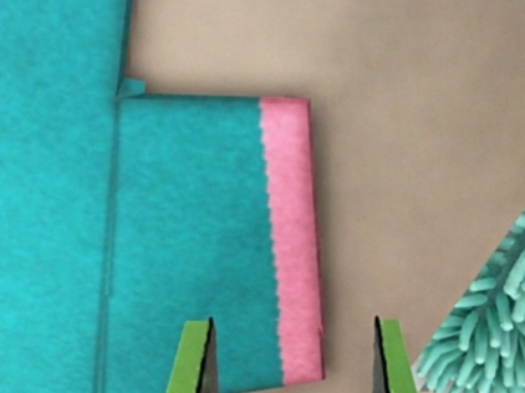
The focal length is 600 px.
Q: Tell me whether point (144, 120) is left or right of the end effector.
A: Looks like left.
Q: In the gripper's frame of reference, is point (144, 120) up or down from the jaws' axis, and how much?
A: Move 5.4 cm up.
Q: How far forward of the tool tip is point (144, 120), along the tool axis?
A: Approx. 3.7 cm.
